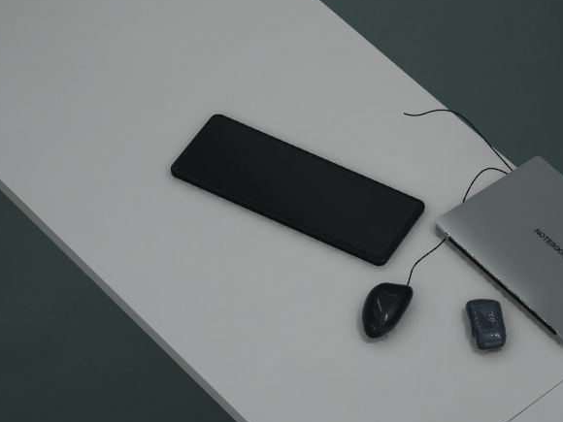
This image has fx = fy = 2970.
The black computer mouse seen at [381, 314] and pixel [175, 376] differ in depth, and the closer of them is the black computer mouse seen at [381, 314].
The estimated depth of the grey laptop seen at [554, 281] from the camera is 4.2 meters.
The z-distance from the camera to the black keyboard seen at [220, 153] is 4.4 meters.
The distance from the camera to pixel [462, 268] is 4.2 meters.
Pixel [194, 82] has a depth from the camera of 4.5 meters.
